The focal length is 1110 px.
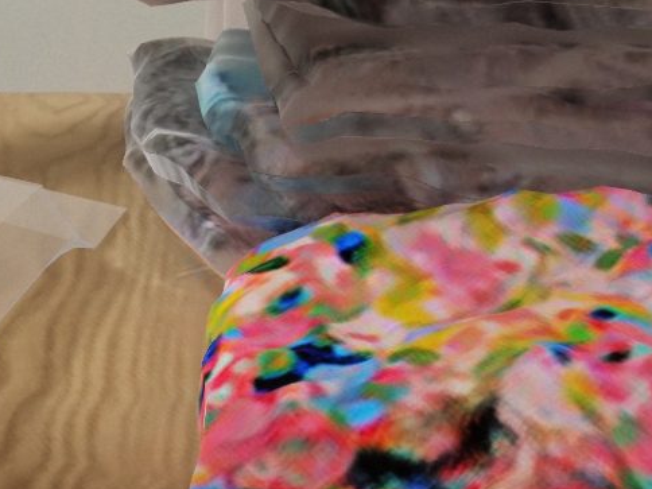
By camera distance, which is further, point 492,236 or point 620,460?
point 492,236

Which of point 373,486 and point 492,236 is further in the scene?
point 492,236

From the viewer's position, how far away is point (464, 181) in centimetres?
45.2

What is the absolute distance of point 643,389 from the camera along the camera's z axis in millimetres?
356

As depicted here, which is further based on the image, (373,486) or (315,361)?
(315,361)

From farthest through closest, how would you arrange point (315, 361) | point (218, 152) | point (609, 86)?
point (218, 152), point (609, 86), point (315, 361)

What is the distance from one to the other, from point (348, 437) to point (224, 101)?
193mm

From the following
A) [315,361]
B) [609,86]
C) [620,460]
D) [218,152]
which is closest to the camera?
[620,460]

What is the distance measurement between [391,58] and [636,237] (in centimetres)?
11.4

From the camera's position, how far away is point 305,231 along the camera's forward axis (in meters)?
0.45

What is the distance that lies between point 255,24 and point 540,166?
18.4cm

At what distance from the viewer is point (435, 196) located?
456 mm

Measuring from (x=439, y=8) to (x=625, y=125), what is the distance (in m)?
0.09

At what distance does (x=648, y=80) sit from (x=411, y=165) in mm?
97

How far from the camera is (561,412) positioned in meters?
0.35

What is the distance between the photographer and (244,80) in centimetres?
50.9

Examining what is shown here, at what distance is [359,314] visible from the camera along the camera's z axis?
1.338ft

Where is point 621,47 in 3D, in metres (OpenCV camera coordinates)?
(0.116, -0.077, 0.442)

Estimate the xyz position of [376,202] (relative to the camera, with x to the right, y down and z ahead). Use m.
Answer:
(0.021, -0.018, 0.472)

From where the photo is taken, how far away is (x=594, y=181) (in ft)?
1.50

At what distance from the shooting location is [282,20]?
487 millimetres

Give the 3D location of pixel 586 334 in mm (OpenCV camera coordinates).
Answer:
(86, 30, 379)

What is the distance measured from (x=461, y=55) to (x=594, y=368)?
13.9 centimetres
